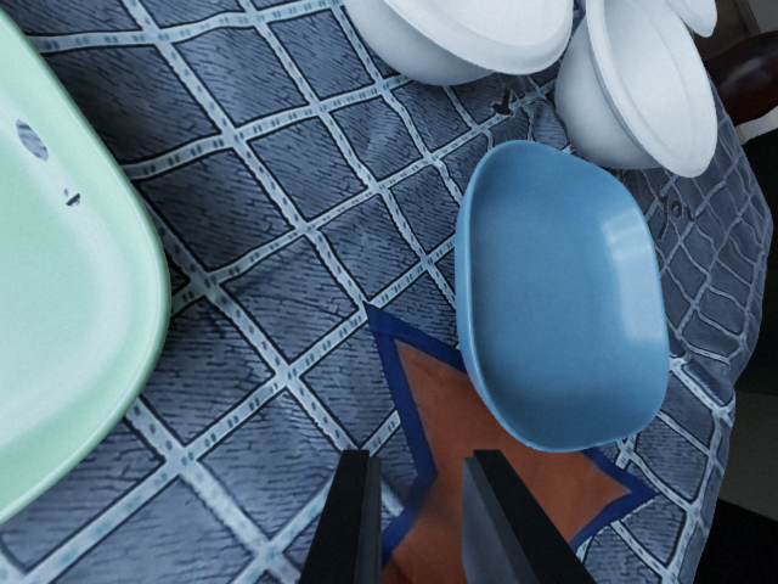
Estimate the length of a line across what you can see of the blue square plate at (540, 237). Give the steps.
Real size: about 14.8 cm
Edge pixels: (535, 142), (579, 450)
Apparent size = sqrt((579 - 535)^2 + (450 - 142)^2) = 311 px
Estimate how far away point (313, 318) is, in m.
0.102
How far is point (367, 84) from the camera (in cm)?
13.1
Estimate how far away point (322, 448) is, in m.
0.099
